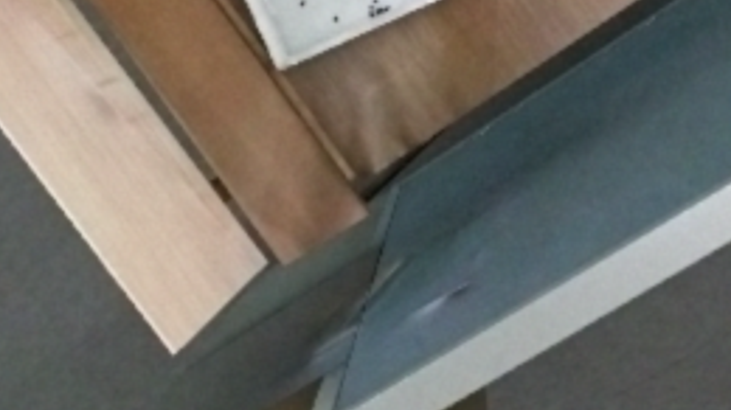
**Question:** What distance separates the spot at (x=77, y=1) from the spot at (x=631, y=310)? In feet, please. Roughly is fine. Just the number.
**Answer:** 5

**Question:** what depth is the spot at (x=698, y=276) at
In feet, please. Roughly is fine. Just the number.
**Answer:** 5

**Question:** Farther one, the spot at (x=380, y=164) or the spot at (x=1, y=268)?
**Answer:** spot at (x=1, y=268)

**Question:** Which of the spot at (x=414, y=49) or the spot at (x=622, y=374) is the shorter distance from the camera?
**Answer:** spot at (x=414, y=49)

